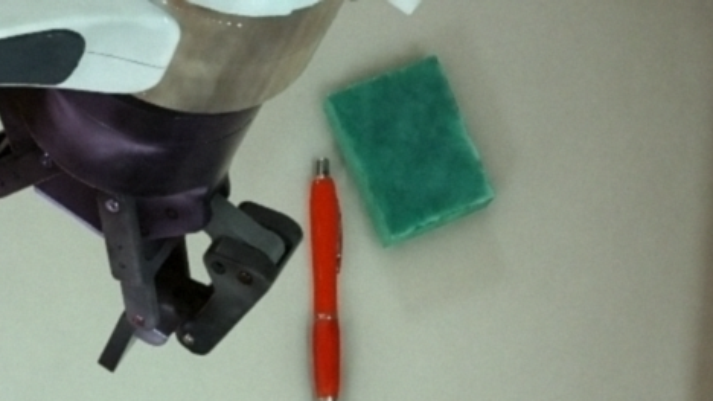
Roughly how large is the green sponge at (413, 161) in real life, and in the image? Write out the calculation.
Actual span ≈ 8.4 cm
Endpoints: (378, 76), (441, 227)
Apparent span = √((441 − 378)² + (227 − 76)²) = 164 px
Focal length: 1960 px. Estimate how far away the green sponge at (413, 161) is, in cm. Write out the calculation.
Distance from the camera = focal length × actual span / apparent span = 1960 × 8.4 / 164 = 100.4 cm
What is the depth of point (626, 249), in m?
1.014
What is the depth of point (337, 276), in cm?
100.1
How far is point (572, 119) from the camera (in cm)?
102.4
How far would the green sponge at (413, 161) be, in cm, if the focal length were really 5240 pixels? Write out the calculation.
Distance from the camera = focal length × actual span / apparent span = 5240 × 8.4 / 164 = 268.4 cm
